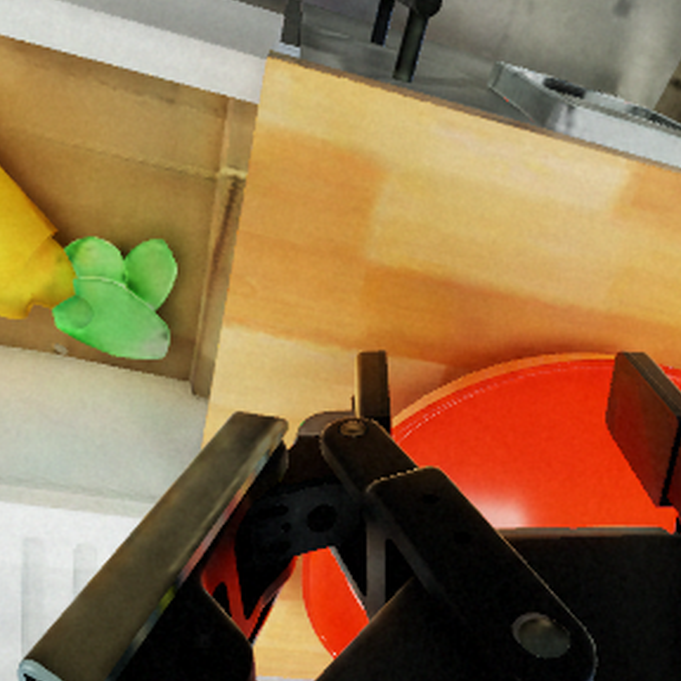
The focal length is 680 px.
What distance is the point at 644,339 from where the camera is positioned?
21.9cm

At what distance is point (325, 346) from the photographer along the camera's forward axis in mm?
216

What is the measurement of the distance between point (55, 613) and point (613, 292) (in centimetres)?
24.2

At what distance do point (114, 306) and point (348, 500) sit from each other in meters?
0.20

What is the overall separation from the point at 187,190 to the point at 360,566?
0.21 meters

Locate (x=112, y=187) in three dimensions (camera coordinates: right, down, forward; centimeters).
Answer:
(-9.0, -5.9, 28.8)

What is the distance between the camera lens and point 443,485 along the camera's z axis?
98mm

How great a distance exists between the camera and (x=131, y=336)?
0.29 m

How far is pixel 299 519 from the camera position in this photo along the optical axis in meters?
0.12

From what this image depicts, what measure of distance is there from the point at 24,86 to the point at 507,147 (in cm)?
18.5

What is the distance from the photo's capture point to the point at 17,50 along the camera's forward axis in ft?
0.87

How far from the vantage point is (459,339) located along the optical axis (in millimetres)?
217

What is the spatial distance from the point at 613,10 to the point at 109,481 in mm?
664

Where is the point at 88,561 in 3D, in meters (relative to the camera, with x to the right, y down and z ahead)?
(-0.094, 0.086, 0.260)

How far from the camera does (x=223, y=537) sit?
9.8cm

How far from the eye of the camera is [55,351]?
329 millimetres

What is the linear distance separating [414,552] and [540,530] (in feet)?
0.08

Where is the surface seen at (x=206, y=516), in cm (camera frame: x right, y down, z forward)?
(-1.8, 2.5, 9.5)
